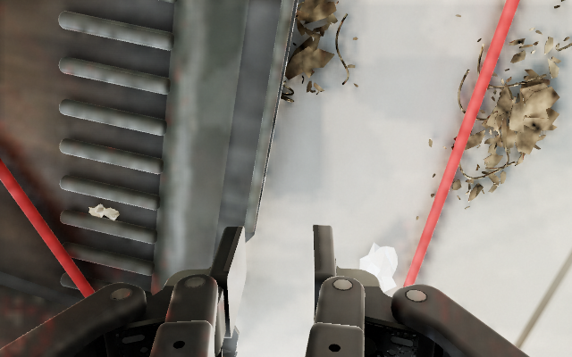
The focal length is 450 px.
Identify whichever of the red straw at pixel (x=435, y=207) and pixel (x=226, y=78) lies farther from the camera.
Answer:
the red straw at pixel (x=435, y=207)
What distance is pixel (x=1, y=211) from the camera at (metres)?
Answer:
0.225 metres
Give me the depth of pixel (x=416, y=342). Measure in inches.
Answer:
4.4 inches
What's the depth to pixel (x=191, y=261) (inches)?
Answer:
8.5 inches
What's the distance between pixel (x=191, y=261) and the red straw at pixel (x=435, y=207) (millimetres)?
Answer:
124 millimetres
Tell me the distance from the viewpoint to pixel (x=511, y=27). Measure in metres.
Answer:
0.197 metres
